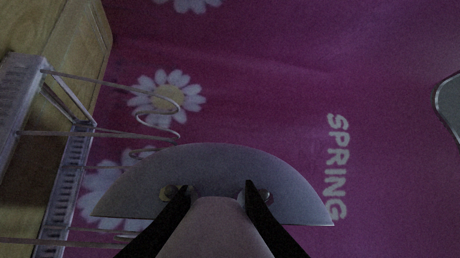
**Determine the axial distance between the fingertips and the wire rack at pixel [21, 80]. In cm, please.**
14.2cm

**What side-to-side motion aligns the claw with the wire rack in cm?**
Left: 22.6cm

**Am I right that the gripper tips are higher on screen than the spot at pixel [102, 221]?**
Yes

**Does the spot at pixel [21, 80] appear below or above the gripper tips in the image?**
Above

